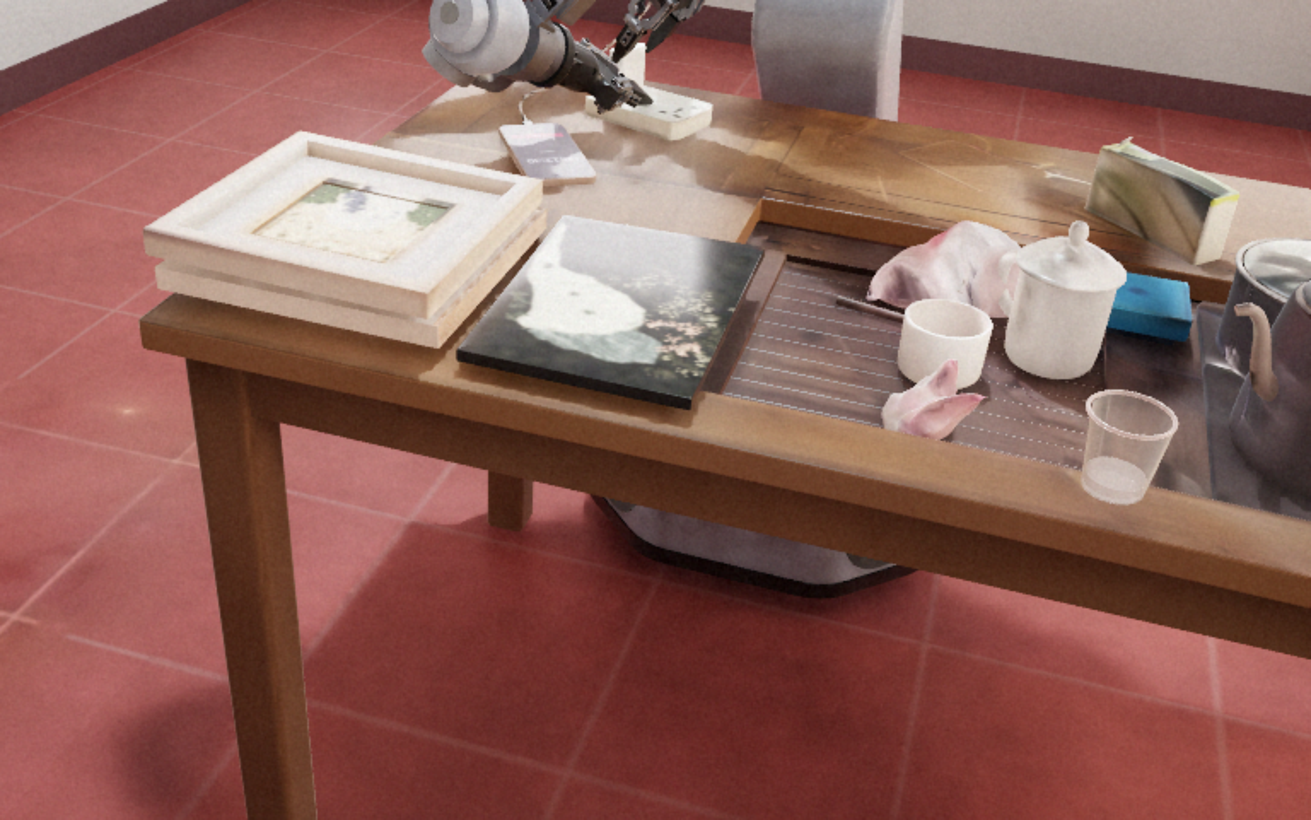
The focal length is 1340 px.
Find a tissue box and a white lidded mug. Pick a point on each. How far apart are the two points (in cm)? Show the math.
Tissue box: at (1194, 221), depth: about 133.5 cm
White lidded mug: at (1054, 320), depth: about 117.2 cm
Difference in the image plane: about 21.8 cm
Depth difference = 133.5 - 117.2 = 16.3 cm
Distance = sqrt(difference in the image plane^2 + depth difference^2) = sqrt(21.8^2 + 16.3^2) = 27.2 cm
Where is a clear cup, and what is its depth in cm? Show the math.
Pixel: (1120, 419)
Edges: (1125, 503), (1133, 391)
Size in the image = sqrt((1133 - 1125)^2 + (503 - 391)^2) = 112 px
Actual size: about 8.3 cm
Depth = focal length * actual size / size in the image = 1340 * 8.3 / 112 = 99.3 cm
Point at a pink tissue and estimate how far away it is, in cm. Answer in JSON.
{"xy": [941, 400], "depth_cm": 106.2}
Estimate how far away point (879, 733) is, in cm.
174.5
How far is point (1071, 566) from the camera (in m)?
1.009
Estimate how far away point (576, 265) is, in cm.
120.7
